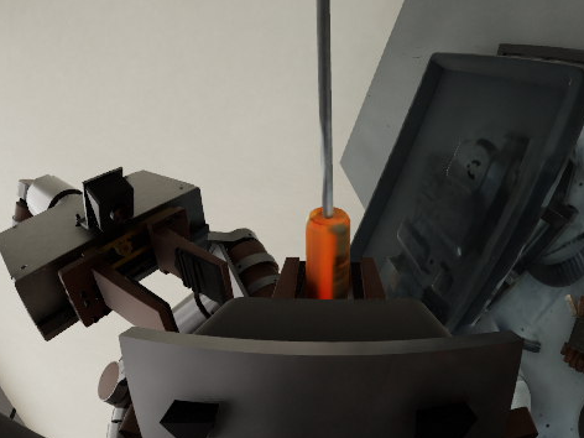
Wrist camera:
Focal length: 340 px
the orange screwdriver at 330,250 distance from point 66,275 - 0.146 m
farther from viewpoint the orange screwdriver at 330,250 vs the dark grey case lid at 490,151 - the dark grey case lid
shallower of point 380,250 and point 434,142 - point 434,142
point 530,402 to the dark grey case lid at 490,151 straight line - 0.289 m
